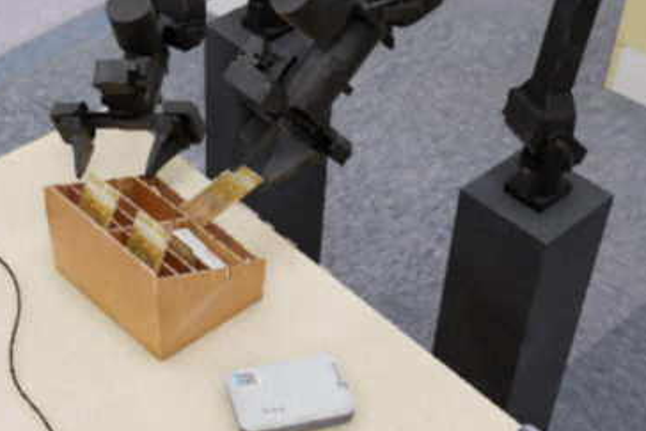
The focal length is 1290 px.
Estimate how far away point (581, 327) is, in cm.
249.4
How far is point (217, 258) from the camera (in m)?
1.465
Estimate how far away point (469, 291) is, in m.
1.741
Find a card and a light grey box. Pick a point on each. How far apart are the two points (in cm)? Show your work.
Card: pixel (203, 206), depth ≈ 137.8 cm
Light grey box: pixel (267, 414), depth ≈ 134.4 cm
Difference across the image ≈ 22.9 cm
Depth difference = 137.8 - 134.4 = 3.4 cm
Distance = √(difference across the image² + depth difference²) = √(22.9² + 3.4²) = 23.2 cm
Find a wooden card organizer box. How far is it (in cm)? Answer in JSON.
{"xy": [231, 291], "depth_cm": 144.6}
